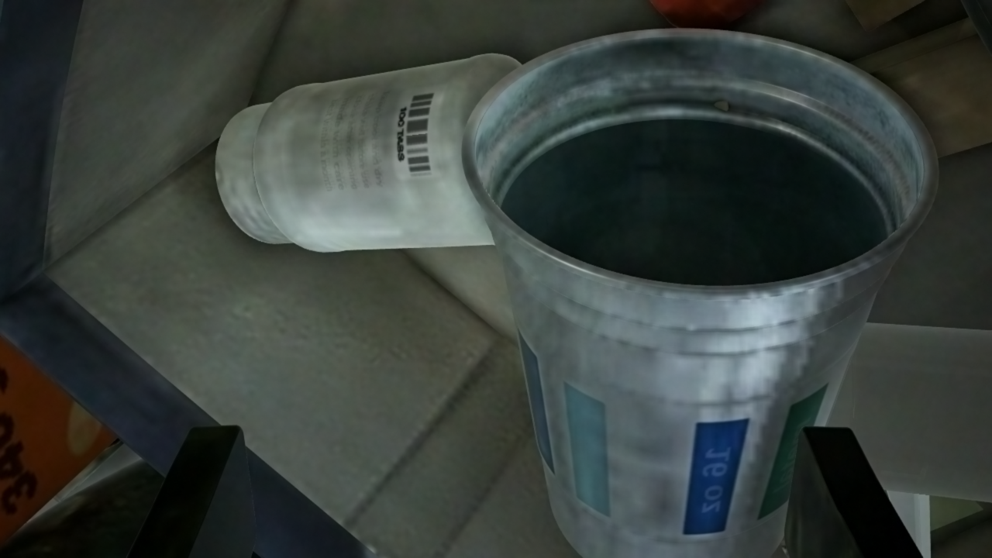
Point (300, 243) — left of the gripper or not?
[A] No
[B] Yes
[B] Yes
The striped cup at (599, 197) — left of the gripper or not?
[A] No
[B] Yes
[A] No
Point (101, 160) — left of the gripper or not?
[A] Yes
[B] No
[A] Yes
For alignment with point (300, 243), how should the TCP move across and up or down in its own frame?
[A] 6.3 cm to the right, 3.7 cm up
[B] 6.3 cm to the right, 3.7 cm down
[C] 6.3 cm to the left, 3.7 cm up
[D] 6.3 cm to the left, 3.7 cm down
[D] 6.3 cm to the left, 3.7 cm down
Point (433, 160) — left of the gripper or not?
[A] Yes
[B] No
[A] Yes
